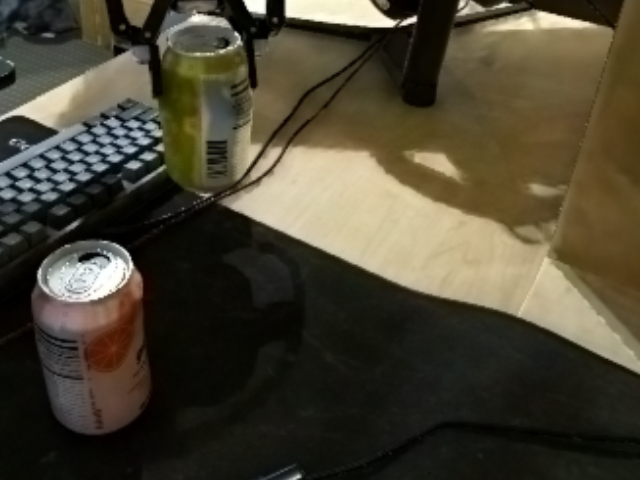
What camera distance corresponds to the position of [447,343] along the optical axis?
575 millimetres

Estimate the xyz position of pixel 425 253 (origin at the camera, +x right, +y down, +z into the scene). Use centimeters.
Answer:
(9.3, 0.8, 67.8)

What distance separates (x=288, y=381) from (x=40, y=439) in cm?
16.8

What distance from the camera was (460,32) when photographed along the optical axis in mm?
1061

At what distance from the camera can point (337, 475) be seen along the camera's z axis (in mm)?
493

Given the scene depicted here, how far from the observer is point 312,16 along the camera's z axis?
3.529 feet

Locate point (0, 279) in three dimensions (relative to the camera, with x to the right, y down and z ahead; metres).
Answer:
(-0.242, 0.026, 0.582)

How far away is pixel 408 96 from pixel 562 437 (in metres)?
0.473

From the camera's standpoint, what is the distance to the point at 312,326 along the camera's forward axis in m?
0.598

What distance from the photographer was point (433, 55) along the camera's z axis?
83.2cm

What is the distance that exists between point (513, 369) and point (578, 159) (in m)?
0.171

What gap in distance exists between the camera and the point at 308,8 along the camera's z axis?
1098 mm

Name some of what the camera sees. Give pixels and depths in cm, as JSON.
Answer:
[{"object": "yellow can", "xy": [188, 100], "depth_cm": 54.6}, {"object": "pink can", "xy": [94, 320], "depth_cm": 44.2}]

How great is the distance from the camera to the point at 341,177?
0.761 meters
